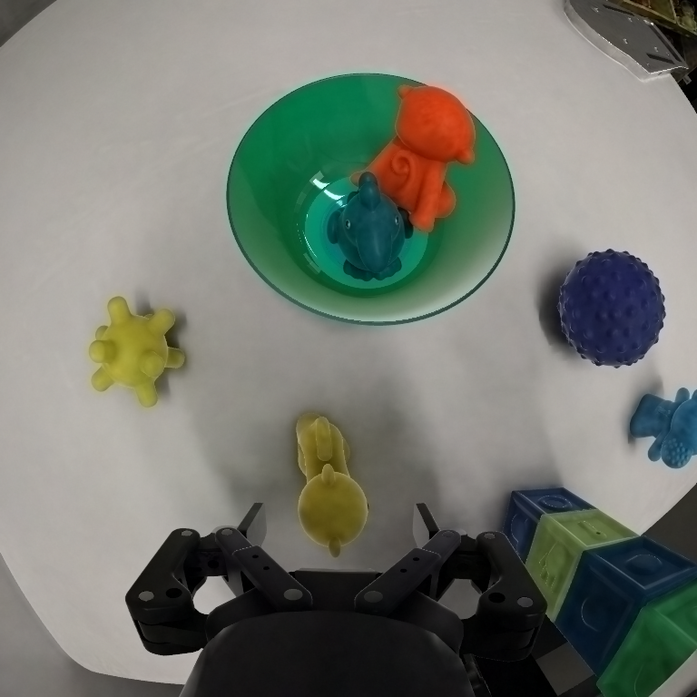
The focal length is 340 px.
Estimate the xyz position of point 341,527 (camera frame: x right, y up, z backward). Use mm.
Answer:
(-4, -92, -160)

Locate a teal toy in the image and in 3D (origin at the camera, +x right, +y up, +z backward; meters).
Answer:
(362, 241), at (0.007, 0.056, -0.175)

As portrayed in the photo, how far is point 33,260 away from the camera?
238 mm

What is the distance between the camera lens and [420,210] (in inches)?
7.31

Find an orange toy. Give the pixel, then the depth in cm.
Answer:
(439, 115), 14.4 cm

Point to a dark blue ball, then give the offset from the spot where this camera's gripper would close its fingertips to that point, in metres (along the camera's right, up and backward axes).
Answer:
(613, 289), offset (0.168, 0.134, 0.023)

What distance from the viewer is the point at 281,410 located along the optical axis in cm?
23.8

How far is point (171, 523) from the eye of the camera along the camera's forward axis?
0.236 meters

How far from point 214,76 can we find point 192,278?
209 mm

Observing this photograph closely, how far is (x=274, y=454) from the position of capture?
23.7 cm

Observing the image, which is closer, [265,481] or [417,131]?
[417,131]

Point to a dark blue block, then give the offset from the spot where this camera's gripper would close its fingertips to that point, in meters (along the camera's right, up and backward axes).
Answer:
(605, 583), offset (0.129, -0.016, 0.084)

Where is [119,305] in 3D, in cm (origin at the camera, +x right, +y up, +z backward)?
(-14.7, 2.8, -18.6)

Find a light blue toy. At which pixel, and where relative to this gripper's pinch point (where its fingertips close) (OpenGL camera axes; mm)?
(652,419), offset (269, 35, -22)

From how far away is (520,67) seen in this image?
0.791ft

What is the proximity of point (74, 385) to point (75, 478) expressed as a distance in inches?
3.60

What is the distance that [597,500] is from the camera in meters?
0.237

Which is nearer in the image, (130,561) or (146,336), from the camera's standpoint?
(146,336)

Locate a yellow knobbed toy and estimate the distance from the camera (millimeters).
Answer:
(124, 349), 182 millimeters

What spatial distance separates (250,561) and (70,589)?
37.7 cm

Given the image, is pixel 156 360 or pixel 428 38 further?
pixel 428 38

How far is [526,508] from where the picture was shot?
20.7 cm

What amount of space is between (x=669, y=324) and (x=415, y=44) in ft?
1.239
